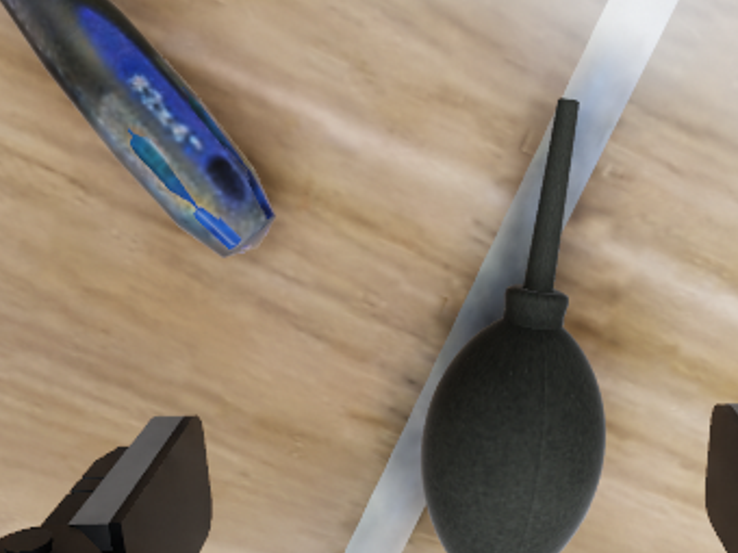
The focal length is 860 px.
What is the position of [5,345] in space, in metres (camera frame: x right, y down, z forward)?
(-0.111, 0.023, 0.284)

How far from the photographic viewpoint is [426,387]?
0.276 meters

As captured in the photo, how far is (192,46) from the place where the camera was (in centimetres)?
25.7

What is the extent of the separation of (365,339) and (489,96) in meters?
0.083

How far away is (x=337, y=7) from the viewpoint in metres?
0.251

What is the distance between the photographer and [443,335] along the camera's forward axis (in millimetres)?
272

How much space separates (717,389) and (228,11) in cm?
18.8

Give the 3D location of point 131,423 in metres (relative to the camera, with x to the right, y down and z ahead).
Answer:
(-0.075, 0.049, 0.288)

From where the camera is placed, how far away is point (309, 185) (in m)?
0.264

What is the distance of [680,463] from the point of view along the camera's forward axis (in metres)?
0.276

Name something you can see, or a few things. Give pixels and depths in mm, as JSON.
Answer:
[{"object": "black air blower", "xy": [526, 508], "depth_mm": 225}]

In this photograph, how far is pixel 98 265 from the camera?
276 mm

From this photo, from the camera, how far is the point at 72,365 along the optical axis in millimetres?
284
